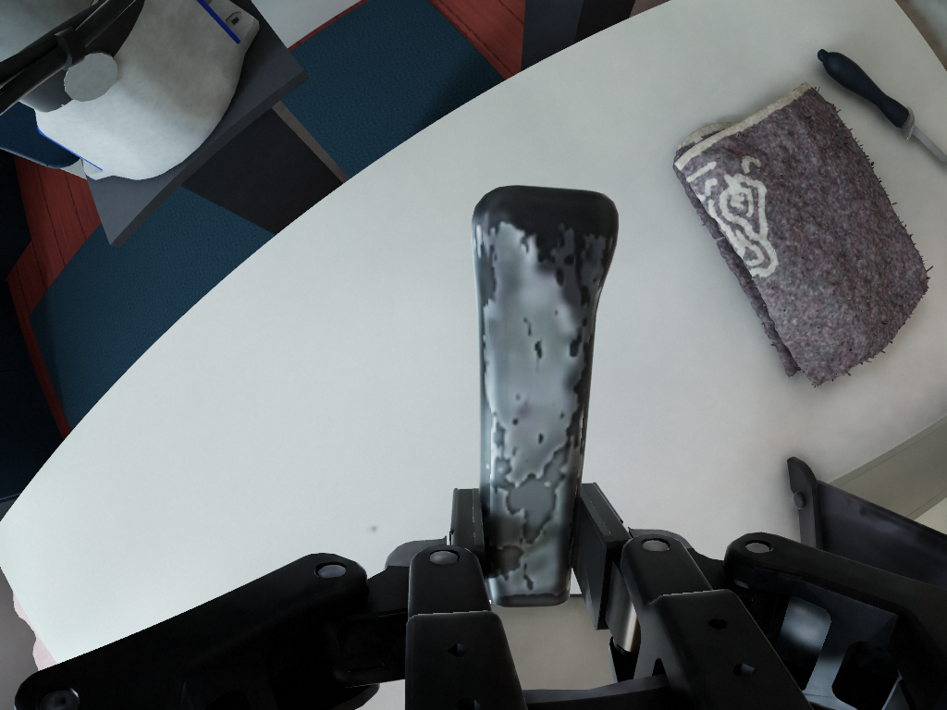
- fingertips to the grey purple towel located at (811, 285) under 56 cm?
- yes
